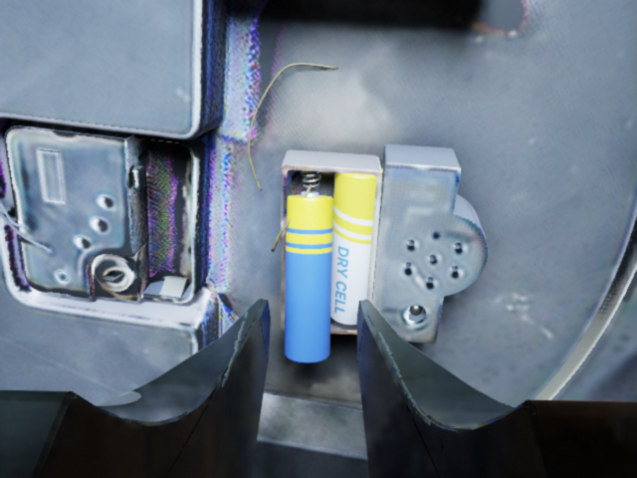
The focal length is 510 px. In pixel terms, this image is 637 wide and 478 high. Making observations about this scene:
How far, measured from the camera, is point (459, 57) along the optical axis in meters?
0.138

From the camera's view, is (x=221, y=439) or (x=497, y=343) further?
(x=497, y=343)

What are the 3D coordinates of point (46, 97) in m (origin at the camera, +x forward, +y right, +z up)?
(0.131, -0.071, 0.037)

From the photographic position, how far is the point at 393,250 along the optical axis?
0.147 metres

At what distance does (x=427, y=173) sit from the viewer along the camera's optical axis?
13.6cm

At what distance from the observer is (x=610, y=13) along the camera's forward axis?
0.130 metres

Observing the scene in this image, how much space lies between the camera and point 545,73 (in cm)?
13.7

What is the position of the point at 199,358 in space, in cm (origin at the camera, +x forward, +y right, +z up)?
(10.1, -2.4, -2.4)

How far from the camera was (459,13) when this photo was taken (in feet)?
0.437

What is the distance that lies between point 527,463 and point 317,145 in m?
0.123

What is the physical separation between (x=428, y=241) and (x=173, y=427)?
0.318 feet

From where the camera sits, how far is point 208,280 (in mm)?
175

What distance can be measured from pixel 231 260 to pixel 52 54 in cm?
7.9

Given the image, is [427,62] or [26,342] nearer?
[427,62]

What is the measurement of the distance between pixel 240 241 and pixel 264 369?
4.5 centimetres

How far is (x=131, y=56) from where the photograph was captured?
0.410 ft
